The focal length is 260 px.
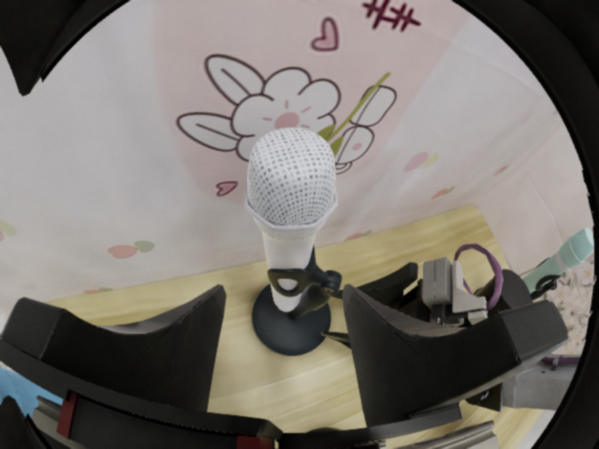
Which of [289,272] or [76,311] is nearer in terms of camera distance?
[289,272]

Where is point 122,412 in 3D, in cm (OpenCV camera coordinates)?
(-2.4, 2.6, 2.3)

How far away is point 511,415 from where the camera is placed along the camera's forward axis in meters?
0.32

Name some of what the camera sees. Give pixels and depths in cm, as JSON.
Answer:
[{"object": "white microphone", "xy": [302, 185], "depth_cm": 10.7}, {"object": "mint green microphone", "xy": [580, 250], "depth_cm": 21.3}]

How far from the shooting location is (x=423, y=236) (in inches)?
19.56

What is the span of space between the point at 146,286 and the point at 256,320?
17.1 centimetres

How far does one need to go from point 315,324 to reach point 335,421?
5.95 inches

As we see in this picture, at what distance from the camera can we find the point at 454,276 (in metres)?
0.20

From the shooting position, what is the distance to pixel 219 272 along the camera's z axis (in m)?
0.37

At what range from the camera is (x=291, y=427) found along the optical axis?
0.917ft

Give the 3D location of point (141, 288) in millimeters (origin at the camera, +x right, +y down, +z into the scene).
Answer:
(-230, 94, 326)

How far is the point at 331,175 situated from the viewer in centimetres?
11.6

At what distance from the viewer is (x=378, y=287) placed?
294mm

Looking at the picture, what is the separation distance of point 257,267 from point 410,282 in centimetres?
22.2

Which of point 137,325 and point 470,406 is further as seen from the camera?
point 470,406

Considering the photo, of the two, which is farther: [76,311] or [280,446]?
[76,311]

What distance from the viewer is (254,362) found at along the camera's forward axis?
12.48 inches

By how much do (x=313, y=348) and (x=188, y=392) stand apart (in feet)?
0.90
